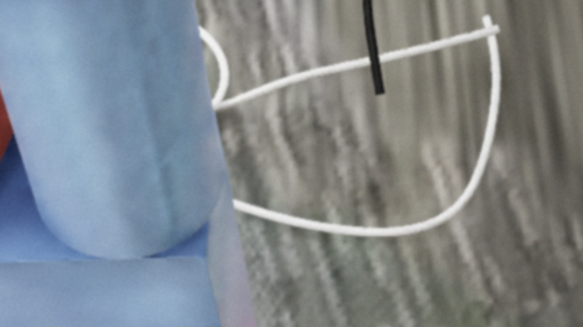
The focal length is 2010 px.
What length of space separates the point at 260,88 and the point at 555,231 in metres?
0.285

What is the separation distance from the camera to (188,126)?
13.96 inches

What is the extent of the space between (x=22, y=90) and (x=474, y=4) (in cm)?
156.3

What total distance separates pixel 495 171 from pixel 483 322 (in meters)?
0.160

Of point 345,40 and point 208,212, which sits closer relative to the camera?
point 208,212

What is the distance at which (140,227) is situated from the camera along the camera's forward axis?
0.364m

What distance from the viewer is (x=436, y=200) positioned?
1.740 metres

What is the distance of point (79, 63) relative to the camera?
1.085ft

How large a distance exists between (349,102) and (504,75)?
142mm

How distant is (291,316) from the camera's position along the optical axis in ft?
5.505

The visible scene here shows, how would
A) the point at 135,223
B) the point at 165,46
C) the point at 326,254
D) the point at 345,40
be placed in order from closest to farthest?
1. the point at 165,46
2. the point at 135,223
3. the point at 326,254
4. the point at 345,40

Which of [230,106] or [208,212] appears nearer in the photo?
[208,212]

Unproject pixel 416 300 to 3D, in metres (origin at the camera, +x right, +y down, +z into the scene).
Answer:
(0.104, 0.114, 1.675)

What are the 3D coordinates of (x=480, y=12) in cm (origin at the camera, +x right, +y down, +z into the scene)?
(17.6, -14.1, 187.6)

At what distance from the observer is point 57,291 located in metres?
0.381

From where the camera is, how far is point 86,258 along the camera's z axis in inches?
14.68

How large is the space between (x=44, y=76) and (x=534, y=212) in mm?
1410

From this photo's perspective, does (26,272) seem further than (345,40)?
No

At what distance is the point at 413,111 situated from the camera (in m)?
1.807

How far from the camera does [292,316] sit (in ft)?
5.504

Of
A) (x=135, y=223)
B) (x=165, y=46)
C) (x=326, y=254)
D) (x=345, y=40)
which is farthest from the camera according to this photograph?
(x=345, y=40)

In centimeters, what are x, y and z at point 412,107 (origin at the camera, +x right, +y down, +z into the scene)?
(10.9, -5.0, 181.0)

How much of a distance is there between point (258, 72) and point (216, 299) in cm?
147.8
